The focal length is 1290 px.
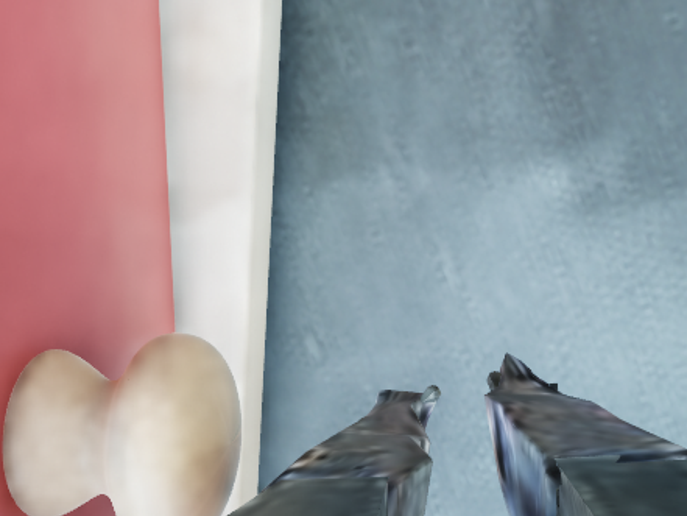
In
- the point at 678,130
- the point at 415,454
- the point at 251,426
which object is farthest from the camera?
the point at 251,426

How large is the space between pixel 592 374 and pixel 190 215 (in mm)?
63

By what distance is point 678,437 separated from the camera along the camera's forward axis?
0.610 ft

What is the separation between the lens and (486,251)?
0.19m

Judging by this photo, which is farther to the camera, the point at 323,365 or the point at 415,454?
the point at 323,365

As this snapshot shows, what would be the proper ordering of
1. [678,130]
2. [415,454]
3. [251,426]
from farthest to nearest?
[251,426] → [678,130] → [415,454]

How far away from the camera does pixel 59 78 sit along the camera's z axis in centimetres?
15.4

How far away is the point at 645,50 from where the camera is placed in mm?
176

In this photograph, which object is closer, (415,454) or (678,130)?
(415,454)

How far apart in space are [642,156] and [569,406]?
5.8 centimetres

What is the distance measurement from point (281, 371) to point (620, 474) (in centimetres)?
9.7

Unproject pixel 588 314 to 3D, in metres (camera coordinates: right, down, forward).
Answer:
(0.036, 0.008, 0.186)

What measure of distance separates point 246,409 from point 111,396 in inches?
2.20

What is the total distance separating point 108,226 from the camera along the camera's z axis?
16.8 centimetres

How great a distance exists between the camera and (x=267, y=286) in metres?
0.20

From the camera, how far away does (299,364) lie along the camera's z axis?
20.2 cm

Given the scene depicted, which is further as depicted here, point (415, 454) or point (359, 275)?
point (359, 275)

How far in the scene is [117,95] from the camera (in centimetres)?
17.0

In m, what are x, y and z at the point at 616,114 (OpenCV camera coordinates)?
(0.038, -0.020, 0.179)

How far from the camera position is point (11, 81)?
0.14 m

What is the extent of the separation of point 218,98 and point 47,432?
0.202ft

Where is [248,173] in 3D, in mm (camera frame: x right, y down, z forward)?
(-14, -12, 187)

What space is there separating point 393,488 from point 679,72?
84 millimetres
